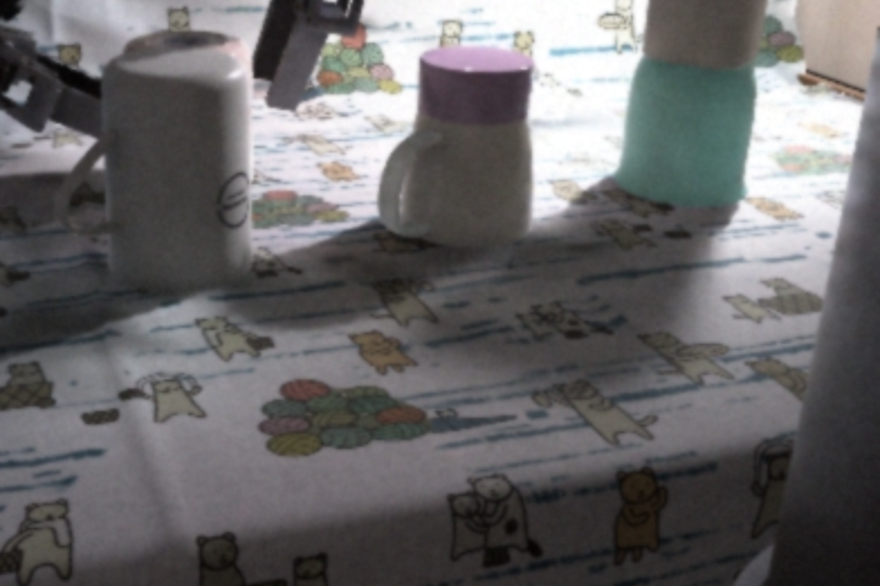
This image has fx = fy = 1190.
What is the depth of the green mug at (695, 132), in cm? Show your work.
Real span: about 7.9 cm
Edges: (624, 125), (752, 138)
Span in the image = sqrt((752 - 624)^2 + (138 - 125)^2) = 129 px
Depth = focal length * real span / span in the image = 1190 * 7.9 / 129 = 72.9 cm
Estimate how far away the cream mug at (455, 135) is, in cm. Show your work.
Real span: about 11.7 cm
Edges: (455, 47), (455, 246)
Span in the image = 246 - 47 = 199 px
Depth = focal length * real span / span in the image = 1190 * 11.7 / 199 = 70.0 cm
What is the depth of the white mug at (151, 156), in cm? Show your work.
Real span: about 12.7 cm
Edges: (149, 49), (154, 291)
Span in the image = sqrt((154 - 149)^2 + (291 - 49)^2) = 242 px
Depth = focal length * real span / span in the image = 1190 * 12.7 / 242 = 62.5 cm
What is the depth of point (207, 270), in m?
0.626
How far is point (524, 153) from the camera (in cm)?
68.2
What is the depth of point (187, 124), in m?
0.593
